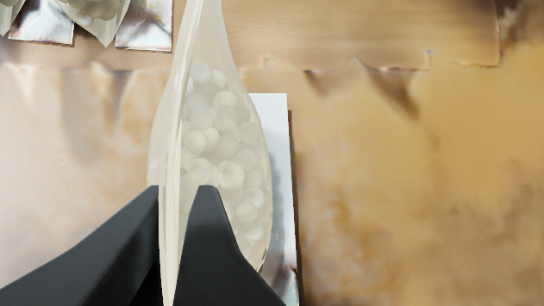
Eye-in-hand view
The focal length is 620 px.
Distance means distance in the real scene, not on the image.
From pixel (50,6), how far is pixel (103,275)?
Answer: Roughly 7.7 inches
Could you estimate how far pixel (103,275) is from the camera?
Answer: Roughly 2.9 inches
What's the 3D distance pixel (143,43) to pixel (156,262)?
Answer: Roughly 6.3 inches
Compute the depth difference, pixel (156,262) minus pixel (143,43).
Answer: Roughly -5.7 inches
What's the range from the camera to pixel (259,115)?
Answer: Roughly 9.4 inches
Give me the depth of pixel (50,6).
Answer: Roughly 9.6 inches
